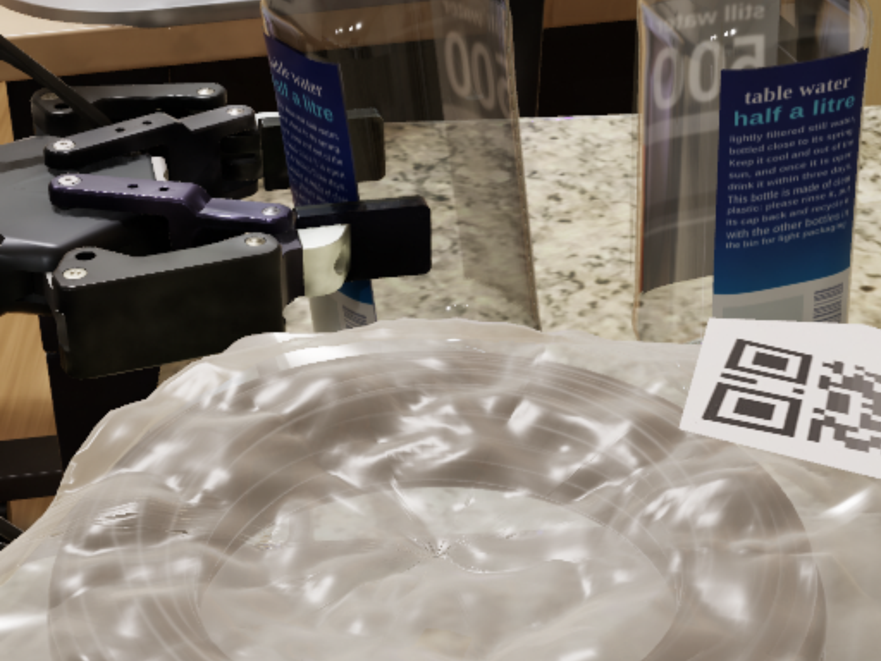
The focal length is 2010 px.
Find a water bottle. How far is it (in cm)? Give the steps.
Pixel: (713, 207)
Edges: (631, 114), (863, 124)
Size in pixels = √((863 − 631)² + (124 − 114)²) = 232 px
Real size ≈ 7.2 cm
Depth = focal length × real size / size in pixels = 2010 × 7.2 / 232 = 62.4 cm
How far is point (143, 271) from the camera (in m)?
0.509
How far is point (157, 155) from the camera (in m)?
0.594
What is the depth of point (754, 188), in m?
0.590
